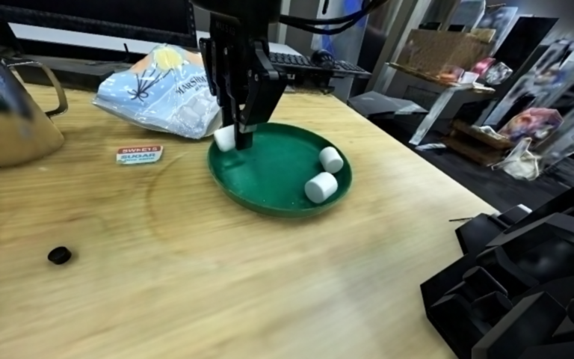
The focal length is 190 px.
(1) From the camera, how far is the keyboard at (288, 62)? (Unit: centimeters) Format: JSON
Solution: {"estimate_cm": 47.1}
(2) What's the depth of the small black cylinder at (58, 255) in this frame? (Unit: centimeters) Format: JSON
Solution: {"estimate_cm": 13.0}
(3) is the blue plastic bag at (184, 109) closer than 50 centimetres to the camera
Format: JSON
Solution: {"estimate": true}
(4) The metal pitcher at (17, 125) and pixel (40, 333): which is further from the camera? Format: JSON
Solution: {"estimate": "metal pitcher at (17, 125)"}
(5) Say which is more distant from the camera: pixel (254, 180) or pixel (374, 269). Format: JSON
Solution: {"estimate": "pixel (254, 180)"}
